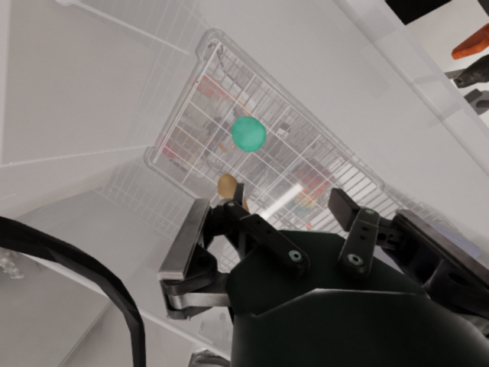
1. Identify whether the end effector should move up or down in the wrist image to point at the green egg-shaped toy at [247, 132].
Up
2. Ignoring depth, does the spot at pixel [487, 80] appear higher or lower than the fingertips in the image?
Higher
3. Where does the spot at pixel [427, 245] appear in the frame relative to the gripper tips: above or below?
Below
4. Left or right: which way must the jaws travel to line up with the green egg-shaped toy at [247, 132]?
Left
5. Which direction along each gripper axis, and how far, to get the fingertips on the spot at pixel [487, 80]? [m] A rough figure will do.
0.35 m to the right; 0.11 m up; 0.19 m forward
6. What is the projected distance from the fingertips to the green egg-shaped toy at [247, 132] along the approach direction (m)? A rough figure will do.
Roughly 0.15 m
